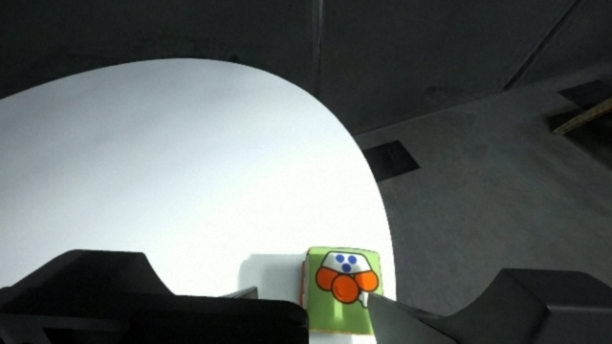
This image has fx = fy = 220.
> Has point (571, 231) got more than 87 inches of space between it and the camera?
no
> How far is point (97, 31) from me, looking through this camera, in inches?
Maybe 24.4 inches.
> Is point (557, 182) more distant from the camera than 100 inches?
no
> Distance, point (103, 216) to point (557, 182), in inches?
76.1 inches
